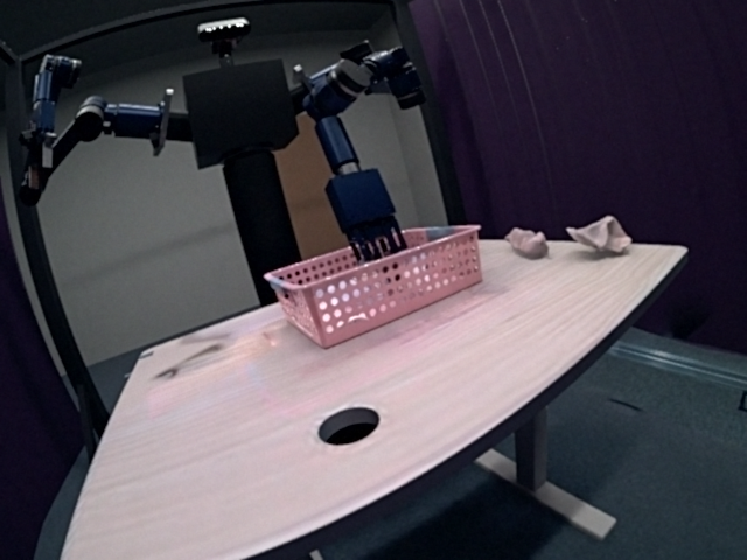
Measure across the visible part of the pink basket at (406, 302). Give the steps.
Physical size ≈ 30.5 cm
Edges: (284, 315), (479, 250)
Size in pixels = √((479 - 284)² + (315 - 250)²) = 206 px
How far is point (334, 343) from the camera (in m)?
0.433
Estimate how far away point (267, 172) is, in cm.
92.6
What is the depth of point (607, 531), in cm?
54.1
